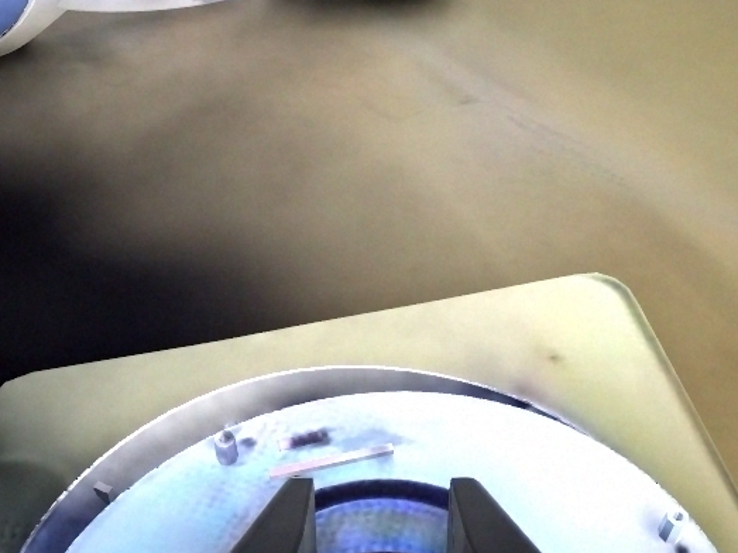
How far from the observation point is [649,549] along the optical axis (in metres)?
0.123

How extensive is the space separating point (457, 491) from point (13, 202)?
17.1 centimetres

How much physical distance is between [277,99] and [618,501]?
17.0 cm

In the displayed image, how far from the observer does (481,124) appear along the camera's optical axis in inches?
10.20

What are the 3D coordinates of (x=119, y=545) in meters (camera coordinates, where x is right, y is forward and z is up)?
(-0.032, 0.122, -0.034)

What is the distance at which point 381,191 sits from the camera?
24.2cm

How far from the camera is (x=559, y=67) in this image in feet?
0.905

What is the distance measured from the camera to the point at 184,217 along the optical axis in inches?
9.29

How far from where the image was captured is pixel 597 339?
16.8cm

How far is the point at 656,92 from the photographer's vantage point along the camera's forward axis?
268 mm

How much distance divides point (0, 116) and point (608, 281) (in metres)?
0.173

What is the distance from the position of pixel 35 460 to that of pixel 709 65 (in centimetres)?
21.2

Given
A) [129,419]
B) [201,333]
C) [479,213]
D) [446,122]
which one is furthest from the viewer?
[446,122]

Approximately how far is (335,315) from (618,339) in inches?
2.72

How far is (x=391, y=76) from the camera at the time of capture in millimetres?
273

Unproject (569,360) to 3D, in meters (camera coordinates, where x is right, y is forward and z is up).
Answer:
(0.034, 0.165, -0.014)

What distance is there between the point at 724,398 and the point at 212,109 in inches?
5.88

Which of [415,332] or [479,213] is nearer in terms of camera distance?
[415,332]

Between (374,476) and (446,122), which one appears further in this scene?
(446,122)

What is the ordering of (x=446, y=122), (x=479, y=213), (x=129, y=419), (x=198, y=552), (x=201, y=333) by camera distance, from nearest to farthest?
1. (x=198, y=552)
2. (x=129, y=419)
3. (x=201, y=333)
4. (x=479, y=213)
5. (x=446, y=122)

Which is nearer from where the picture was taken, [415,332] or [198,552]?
[198,552]

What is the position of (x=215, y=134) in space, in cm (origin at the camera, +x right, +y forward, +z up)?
(-4.1, 25.7, 3.8)

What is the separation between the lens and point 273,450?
13.2 cm
